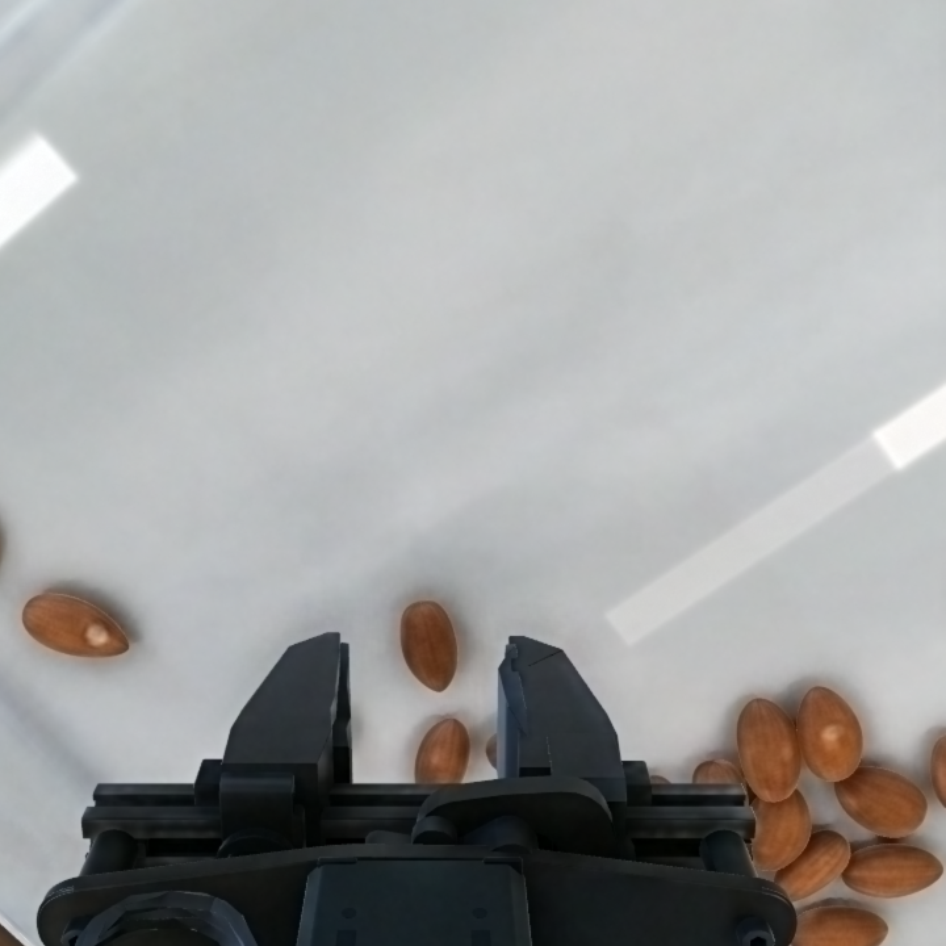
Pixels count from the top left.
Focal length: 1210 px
How far does the point at (894, 761) sit from the gripper fingertips?
Answer:
10 cm.
Compute the lateral displacement of the point at (114, 459) from the center of the fingertips.
Answer:
6 cm left.
camera to the brown almond located at (425, 662) distance pls
Answer:
24 cm.
